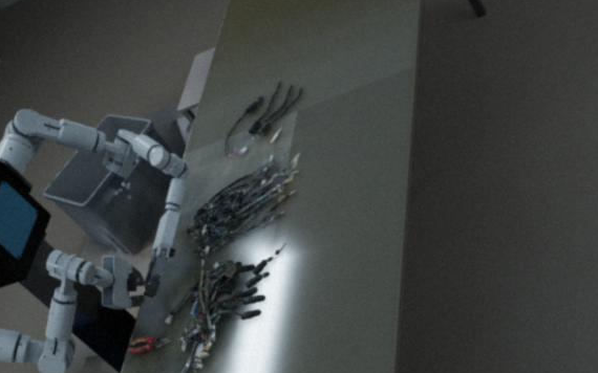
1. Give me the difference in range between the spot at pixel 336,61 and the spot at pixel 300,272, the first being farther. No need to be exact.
Just about 2 ft.
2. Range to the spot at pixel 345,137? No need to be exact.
Somewhere near 11 ft.
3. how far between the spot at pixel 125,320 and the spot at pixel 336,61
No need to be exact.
Roughly 4 ft in a straight line.
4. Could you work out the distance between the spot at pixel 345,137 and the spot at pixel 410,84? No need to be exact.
approx 1 ft
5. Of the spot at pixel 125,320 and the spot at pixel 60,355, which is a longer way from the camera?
I think the spot at pixel 125,320.
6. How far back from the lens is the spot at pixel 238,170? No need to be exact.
Looks like 12 ft.
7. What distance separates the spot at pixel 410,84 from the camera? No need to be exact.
11 ft or so.
